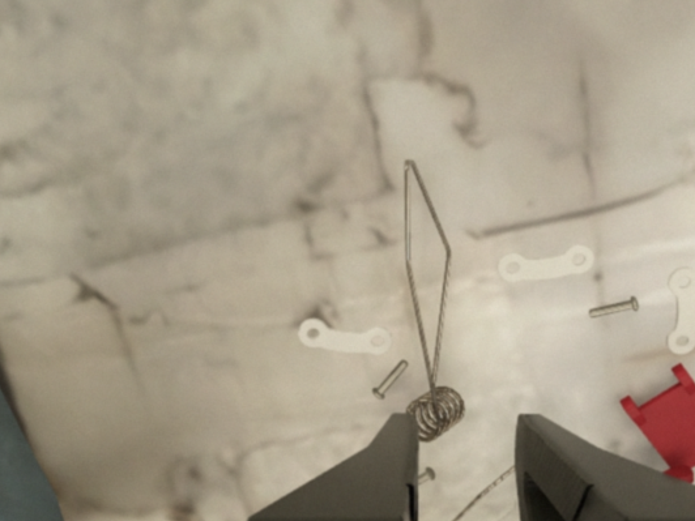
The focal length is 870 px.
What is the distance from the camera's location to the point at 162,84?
0.185m

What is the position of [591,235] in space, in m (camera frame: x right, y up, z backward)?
(0.054, 0.006, -0.193)

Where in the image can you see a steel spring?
(433, 401)

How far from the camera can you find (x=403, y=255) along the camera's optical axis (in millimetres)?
196

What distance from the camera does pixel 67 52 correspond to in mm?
184

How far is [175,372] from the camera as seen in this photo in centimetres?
20.7

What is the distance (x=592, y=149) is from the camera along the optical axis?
186 millimetres

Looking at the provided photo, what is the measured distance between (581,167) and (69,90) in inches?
4.33

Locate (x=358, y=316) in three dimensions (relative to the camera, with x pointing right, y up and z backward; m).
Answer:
(0.003, -0.013, -0.201)

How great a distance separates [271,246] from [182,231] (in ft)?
0.065

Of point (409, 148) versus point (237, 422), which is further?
point (237, 422)

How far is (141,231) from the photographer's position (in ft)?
0.642

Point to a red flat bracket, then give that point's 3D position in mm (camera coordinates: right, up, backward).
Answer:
(681, 427), at (81, -40, -207)

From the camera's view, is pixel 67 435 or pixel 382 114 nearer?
pixel 382 114

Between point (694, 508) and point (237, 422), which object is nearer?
point (694, 508)

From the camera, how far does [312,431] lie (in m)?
0.212

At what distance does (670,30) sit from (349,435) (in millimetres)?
117

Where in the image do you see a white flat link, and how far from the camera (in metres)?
(548, 265), 0.193 metres

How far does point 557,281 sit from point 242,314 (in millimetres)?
72

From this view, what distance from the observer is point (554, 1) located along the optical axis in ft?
0.580
